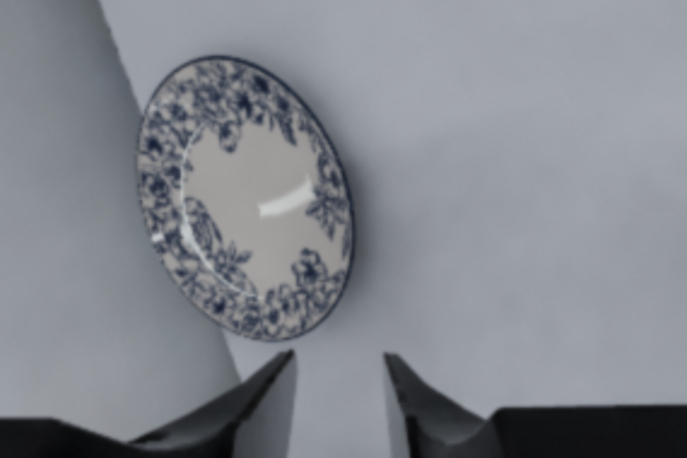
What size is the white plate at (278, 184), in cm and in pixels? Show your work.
True size ≈ 21.7 cm
Edge pixels: (179, 67), (310, 330)
Size in pixels = √((310 − 179)² + (330 − 67)²) = 294 px
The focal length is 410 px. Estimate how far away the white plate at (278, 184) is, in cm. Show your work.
Depth = focal length × true size / size in pixels = 410 × 21.7 / 294 = 30.3 cm
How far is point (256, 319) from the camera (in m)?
0.36
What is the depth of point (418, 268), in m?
0.29
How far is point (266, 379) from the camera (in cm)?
11.4
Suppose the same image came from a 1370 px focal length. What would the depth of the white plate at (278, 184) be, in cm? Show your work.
Depth = focal length × true size / size in pixels = 1370 × 21.7 / 294 = 101.1 cm
